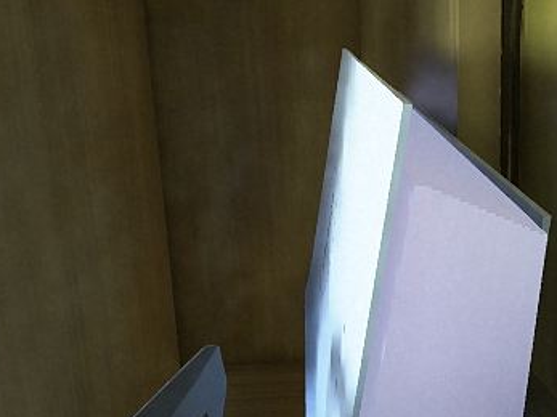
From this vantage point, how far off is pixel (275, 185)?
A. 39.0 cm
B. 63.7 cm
A. 39.0 cm
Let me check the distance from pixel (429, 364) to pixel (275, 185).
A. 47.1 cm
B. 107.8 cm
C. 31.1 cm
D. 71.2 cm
C. 31.1 cm
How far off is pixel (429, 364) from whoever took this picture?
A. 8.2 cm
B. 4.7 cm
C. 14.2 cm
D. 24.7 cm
A. 8.2 cm
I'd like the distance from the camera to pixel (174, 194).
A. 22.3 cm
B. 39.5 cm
B. 39.5 cm
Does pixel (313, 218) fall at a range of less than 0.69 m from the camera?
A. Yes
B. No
A. Yes
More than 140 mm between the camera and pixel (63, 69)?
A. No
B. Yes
B. Yes
